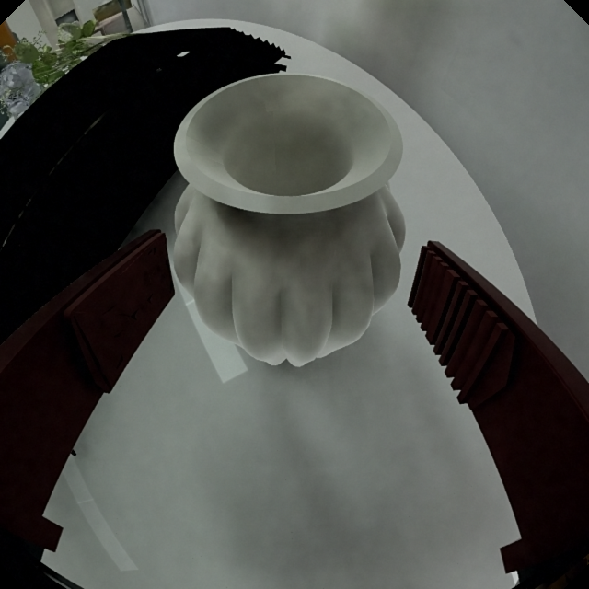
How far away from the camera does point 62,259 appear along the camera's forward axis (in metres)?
0.10

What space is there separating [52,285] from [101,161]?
6.9 cm

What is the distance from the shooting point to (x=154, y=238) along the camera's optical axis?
0.07m

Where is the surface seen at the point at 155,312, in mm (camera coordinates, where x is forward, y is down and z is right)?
(69, 5, -38)

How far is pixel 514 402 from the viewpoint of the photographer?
0.03m

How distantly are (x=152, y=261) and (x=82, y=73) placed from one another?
232 millimetres

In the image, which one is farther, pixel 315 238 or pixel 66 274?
pixel 66 274

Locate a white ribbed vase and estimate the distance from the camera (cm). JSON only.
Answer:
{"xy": [317, 216], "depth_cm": 3.8}

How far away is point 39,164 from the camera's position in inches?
3.61

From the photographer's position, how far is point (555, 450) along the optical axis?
0.02 meters

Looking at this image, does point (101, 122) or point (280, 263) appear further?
point (101, 122)

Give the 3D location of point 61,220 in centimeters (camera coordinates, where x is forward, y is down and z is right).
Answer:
(9.8, -3.7, -11.5)

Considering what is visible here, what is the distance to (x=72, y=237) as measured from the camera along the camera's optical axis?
0.342ft

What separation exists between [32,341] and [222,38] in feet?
0.73

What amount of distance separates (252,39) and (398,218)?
0.22m

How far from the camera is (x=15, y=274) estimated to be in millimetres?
83

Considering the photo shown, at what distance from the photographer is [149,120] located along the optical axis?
121 millimetres

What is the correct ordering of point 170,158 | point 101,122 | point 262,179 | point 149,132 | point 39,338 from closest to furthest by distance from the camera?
point 39,338, point 262,179, point 101,122, point 149,132, point 170,158
